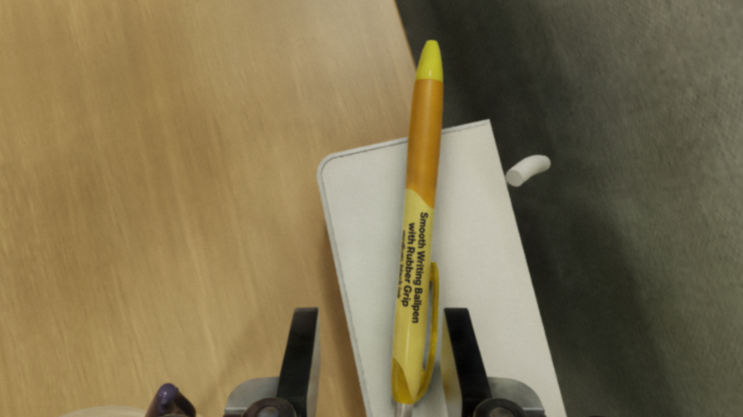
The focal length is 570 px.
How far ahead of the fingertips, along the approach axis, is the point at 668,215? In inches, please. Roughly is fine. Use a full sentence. The approach depth from the fingertips to the point at 668,215 is about 4in.
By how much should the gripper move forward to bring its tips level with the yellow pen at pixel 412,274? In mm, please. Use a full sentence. The yellow pen at pixel 412,274 lies ahead of the gripper tips, along the gripper axis, by 32mm.
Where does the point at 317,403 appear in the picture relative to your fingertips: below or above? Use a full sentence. The point at 317,403 appears below the fingertips in the picture.
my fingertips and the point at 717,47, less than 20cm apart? Yes.
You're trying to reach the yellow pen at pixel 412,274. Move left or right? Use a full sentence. Relative to the gripper, the yellow pen at pixel 412,274 is on the right.
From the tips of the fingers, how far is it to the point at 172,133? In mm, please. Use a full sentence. The gap between the jaw tips and the point at 172,133 is about 180mm.
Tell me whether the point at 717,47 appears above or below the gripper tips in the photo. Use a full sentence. In the photo, the point at 717,47 is above the gripper tips.
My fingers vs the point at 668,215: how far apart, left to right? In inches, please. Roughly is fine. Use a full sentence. The off-center distance of the point at 668,215 from the gripper centerline is 5in right.
